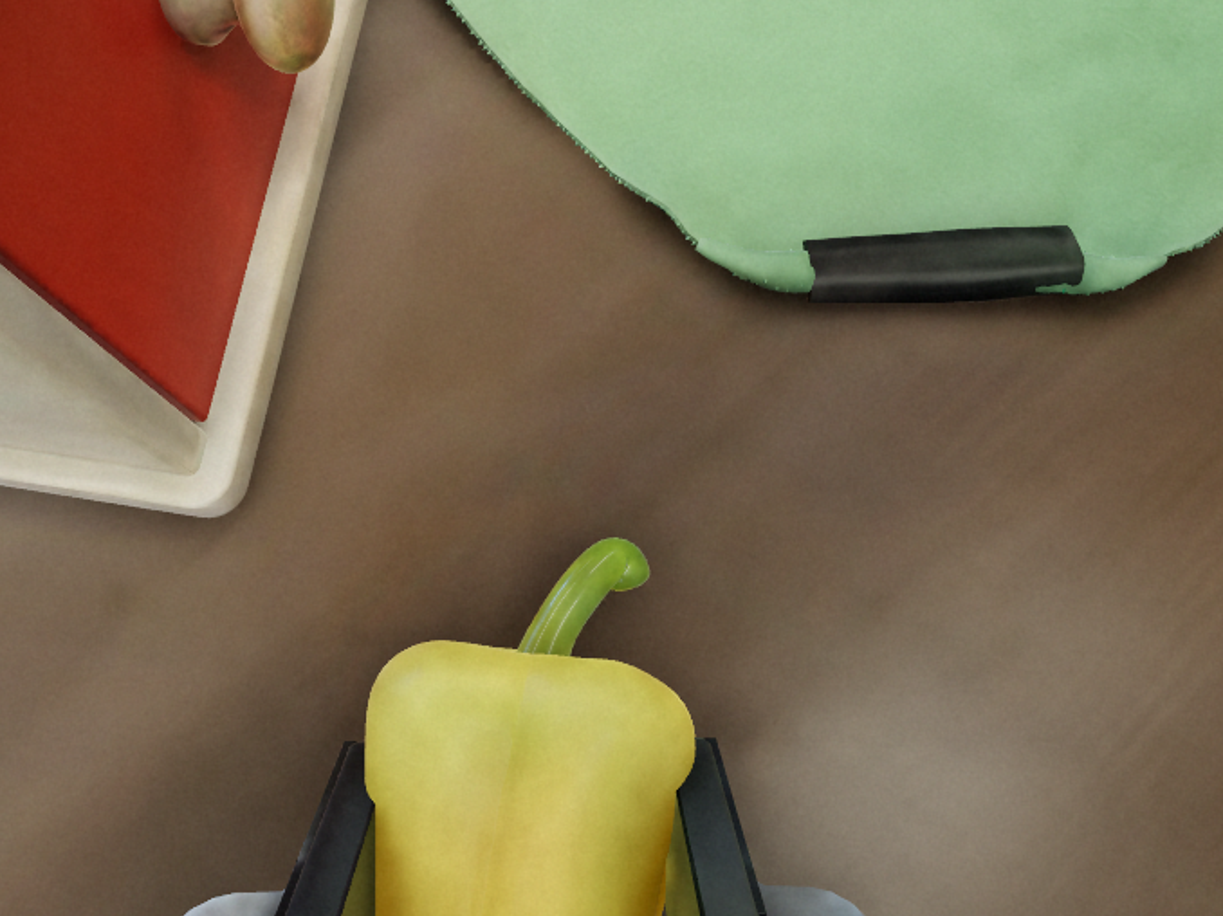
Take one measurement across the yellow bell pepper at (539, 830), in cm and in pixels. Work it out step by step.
Physical size ≈ 3.7 cm
Endpoints: (375, 828), (670, 833)
Size in the image = √((670 − 375)² + (833 − 828)²) = 295 px
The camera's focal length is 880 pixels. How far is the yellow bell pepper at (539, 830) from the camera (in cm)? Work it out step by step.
Depth = focal length × physical size / size in the image = 880 × 3.7 / 295 = 11.0 cm
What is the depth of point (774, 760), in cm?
15.7
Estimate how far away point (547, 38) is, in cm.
19.0
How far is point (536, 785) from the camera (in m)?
0.104
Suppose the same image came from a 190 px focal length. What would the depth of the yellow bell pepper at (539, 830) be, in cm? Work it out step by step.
Depth = focal length × physical size / size in the image = 190 × 3.7 / 295 = 2.4 cm
